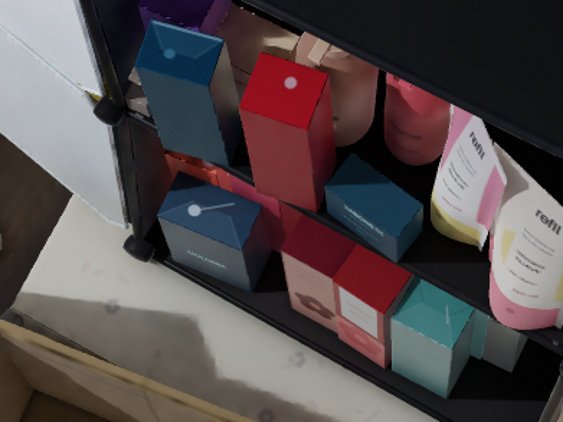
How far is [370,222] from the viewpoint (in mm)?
1557

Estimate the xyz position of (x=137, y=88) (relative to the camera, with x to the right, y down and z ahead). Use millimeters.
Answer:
(-115, -98, 1645)

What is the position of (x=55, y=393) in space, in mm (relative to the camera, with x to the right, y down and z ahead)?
(-209, 169, 1918)

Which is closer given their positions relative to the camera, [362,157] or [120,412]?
[362,157]

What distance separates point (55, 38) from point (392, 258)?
0.311 m

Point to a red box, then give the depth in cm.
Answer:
(290,134), 146.4 cm

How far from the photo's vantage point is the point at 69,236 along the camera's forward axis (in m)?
1.999

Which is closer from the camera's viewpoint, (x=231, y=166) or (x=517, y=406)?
(x=231, y=166)

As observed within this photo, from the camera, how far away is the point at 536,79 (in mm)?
1291

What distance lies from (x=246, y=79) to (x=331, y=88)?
87 millimetres

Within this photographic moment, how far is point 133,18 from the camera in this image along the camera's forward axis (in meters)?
1.591

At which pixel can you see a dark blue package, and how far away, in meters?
[236,238], 1.821 meters

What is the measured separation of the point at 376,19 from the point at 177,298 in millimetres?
715

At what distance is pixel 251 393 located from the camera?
194.3 cm

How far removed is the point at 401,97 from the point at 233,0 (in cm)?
24.5

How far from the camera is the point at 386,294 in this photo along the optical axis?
1735mm

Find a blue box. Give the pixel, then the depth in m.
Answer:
[199, 87], 1.474 m

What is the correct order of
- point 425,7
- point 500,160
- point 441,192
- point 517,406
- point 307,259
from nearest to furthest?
1. point 425,7
2. point 500,160
3. point 441,192
4. point 307,259
5. point 517,406

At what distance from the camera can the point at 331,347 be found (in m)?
1.933

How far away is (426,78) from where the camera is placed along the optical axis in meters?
1.295
